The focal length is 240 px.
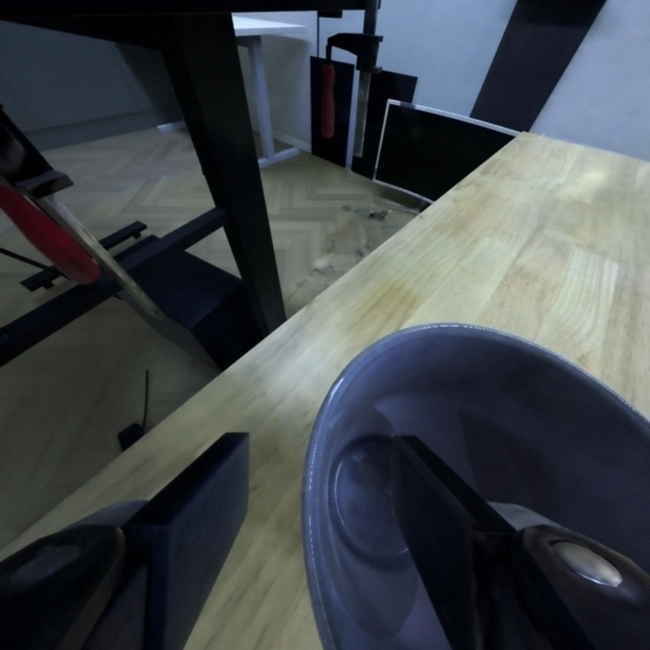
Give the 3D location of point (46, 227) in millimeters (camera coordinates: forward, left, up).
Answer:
(187, 221, 77)

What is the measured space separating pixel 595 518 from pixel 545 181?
0.582 meters

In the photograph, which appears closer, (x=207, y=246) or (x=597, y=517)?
(x=597, y=517)

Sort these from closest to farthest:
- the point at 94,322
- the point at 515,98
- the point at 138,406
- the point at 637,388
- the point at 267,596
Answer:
1. the point at 267,596
2. the point at 637,388
3. the point at 138,406
4. the point at 94,322
5. the point at 515,98

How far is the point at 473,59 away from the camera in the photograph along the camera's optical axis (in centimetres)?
119.1

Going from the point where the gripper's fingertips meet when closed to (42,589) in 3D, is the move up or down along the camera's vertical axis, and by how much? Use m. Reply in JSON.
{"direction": "up", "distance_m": 0.018}

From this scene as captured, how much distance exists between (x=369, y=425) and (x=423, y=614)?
73mm

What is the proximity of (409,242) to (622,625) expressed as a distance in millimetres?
328

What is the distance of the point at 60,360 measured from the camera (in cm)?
91.4

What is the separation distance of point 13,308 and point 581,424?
176.4cm

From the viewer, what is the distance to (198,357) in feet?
2.597

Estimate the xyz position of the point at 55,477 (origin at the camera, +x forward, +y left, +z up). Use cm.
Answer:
(70.1, 80.3, -45.3)

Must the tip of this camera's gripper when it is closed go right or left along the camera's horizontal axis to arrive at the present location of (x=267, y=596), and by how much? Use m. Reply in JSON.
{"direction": "left", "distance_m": 0.029}

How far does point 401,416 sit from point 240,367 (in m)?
0.133

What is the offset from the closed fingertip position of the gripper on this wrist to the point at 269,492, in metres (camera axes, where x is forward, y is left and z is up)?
(0.080, 0.034, -0.064)

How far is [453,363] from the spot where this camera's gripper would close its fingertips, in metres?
0.054

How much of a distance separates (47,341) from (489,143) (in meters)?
2.170

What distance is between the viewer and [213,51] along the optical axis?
0.244 meters

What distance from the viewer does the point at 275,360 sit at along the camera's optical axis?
7.95 inches

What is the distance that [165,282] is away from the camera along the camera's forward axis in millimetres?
628

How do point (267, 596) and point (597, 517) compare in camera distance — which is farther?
point (267, 596)

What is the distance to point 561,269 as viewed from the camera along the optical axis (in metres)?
0.286

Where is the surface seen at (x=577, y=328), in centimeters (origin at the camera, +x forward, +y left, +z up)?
(23.4, -25.0, -0.3)

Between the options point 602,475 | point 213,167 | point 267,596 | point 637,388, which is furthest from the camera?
point 213,167

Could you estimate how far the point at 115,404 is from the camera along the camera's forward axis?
827 millimetres

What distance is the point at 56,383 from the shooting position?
86.4 centimetres

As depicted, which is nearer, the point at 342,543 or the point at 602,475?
the point at 602,475
